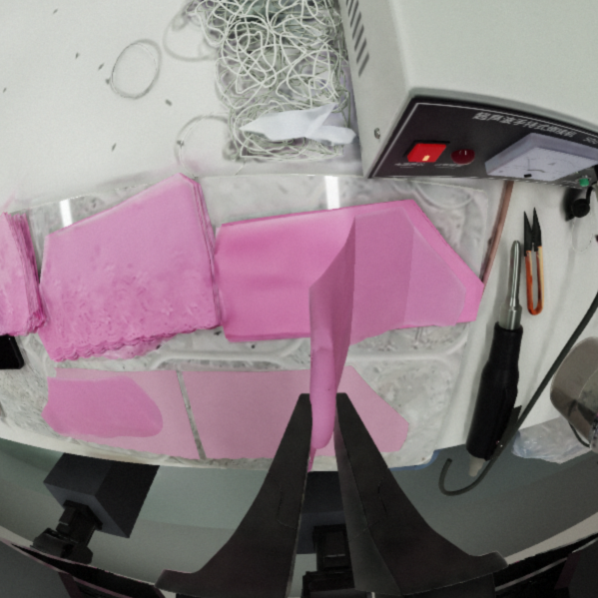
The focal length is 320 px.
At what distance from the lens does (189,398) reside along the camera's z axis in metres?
0.281

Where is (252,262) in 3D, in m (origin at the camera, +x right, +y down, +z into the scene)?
(-0.035, -0.027, 0.231)

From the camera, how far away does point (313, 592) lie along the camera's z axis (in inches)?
10.05

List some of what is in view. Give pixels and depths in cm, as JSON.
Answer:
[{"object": "translucent tray", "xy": [21, 389], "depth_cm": 28.9}, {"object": "black cable", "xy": [441, 481], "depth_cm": 32.9}]

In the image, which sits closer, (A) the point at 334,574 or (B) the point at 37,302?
(B) the point at 37,302

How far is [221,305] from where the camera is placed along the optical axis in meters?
0.244

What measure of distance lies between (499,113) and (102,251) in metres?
0.285

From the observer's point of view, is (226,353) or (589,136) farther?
(226,353)

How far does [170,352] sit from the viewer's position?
0.265 m

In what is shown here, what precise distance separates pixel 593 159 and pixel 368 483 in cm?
21.2

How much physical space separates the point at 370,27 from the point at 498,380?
0.960ft

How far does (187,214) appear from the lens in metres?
0.219

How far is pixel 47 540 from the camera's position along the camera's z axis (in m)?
0.282

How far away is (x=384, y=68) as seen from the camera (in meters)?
0.118

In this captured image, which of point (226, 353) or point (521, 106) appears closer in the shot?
point (521, 106)

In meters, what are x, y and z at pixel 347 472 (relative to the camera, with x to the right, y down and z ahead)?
(0.015, 0.053, 0.086)

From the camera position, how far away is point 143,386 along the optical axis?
27.7 cm

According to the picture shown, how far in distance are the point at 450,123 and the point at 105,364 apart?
34.0cm
